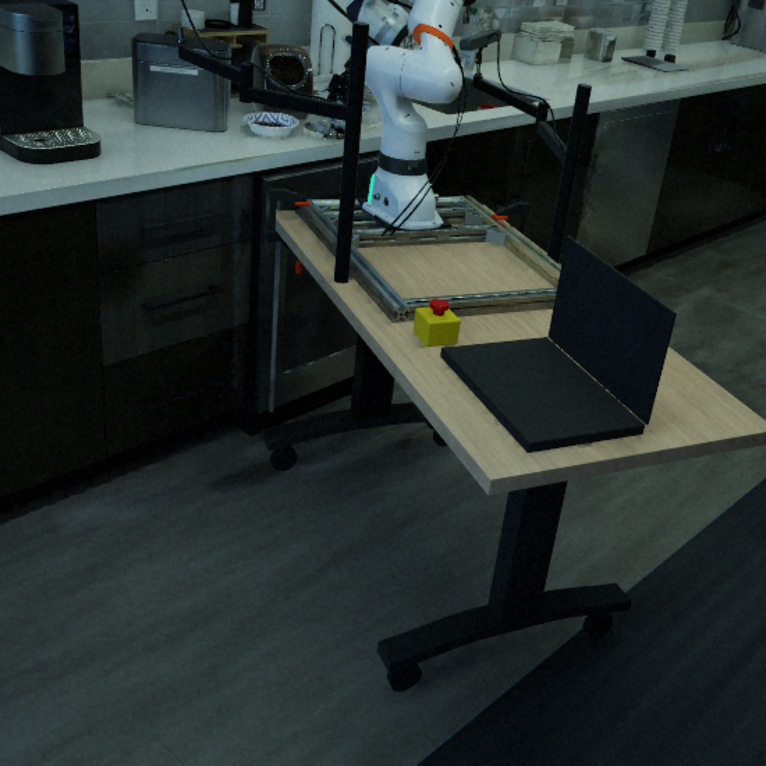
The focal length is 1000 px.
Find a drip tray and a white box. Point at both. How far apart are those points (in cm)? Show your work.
Drip tray: at (70, 151), depth ≈ 230.7 cm
White box: at (556, 48), depth ≈ 417.6 cm
Difference in the image plane ≈ 149.9 cm
Depth difference = 417.6 - 230.7 = 186.9 cm
Total distance = sqrt(difference in the image plane^2 + depth difference^2) = sqrt(149.9^2 + 186.9^2) = 239.6 cm
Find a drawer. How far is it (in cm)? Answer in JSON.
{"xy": [192, 290], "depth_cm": 258.3}
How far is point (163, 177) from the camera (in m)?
2.367
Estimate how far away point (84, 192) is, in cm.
222.3
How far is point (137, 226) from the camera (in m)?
2.375
